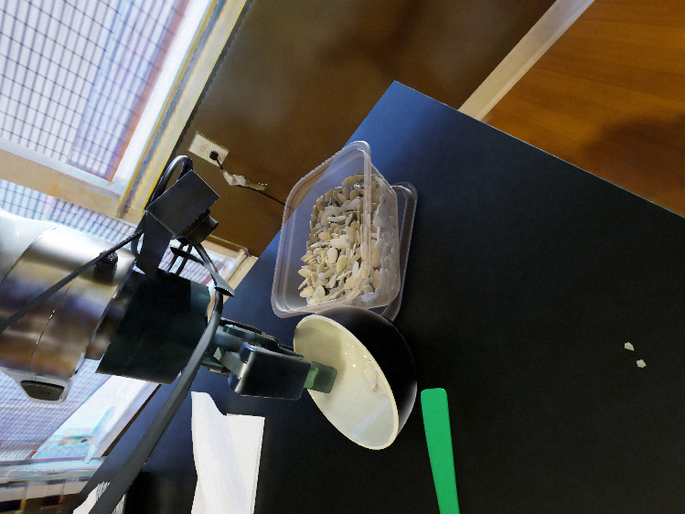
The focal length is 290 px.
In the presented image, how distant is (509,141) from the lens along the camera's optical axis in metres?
0.276

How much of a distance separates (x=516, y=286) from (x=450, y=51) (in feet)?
3.620

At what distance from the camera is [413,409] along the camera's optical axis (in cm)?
25.4

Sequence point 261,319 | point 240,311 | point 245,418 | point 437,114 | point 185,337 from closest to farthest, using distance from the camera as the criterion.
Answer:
point 185,337
point 437,114
point 245,418
point 261,319
point 240,311

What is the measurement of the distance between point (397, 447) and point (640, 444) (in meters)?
0.152

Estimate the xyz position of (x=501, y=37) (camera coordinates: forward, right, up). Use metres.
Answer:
(1.066, 0.540, 0.760)

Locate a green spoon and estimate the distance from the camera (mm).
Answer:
[434,404], 238 mm

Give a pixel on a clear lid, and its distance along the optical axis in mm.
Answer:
(405, 202), 330 mm

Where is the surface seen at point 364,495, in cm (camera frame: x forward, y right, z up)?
(25.8, 1.7, -20.8)

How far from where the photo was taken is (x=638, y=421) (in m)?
0.171

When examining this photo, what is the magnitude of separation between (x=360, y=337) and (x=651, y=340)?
15.9 cm

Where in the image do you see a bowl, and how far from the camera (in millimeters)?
[363,329], 209 millimeters

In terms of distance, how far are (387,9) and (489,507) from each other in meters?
1.132

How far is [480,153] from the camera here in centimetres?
29.3

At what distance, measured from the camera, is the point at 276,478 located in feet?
1.102

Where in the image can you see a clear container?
(384, 247)

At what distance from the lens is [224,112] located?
2.949ft

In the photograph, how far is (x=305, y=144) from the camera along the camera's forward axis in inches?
41.80

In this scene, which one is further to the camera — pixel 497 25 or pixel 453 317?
pixel 497 25

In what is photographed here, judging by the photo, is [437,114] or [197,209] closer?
[197,209]

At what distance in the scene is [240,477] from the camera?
37.2 cm

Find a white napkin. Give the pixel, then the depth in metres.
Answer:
[238, 442], 0.399 metres
